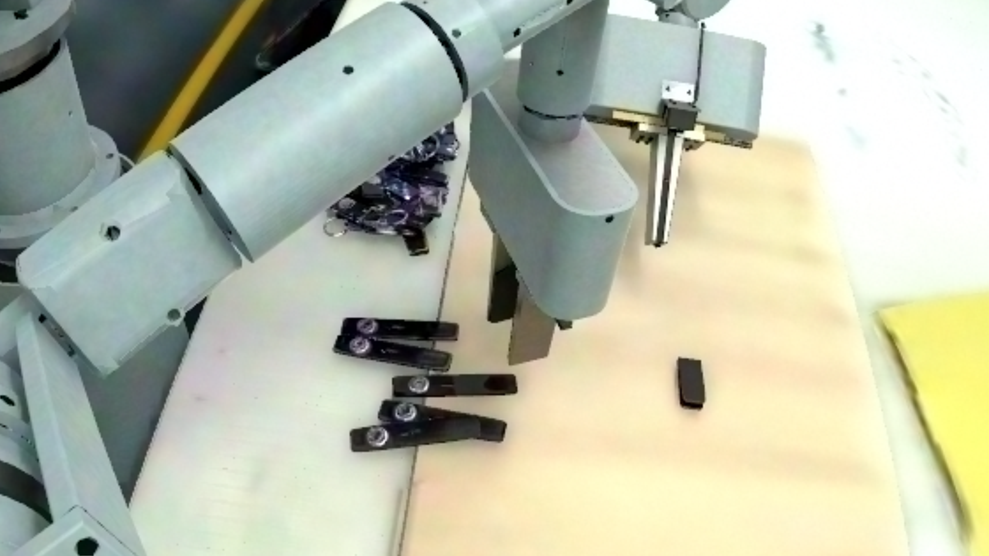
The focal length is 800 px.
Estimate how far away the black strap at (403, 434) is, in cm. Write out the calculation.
True size ≈ 9.4 cm
Edges: (349, 441), (479, 425)
Apparent size = √((479 - 349)² + (441 - 425)²) = 131 px
Distance from the camera = focal length × true size / apparent size = 800 × 9.4 / 131 = 57.4 cm
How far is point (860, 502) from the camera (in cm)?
56.4
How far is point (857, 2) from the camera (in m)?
1.189
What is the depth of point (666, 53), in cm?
62.6
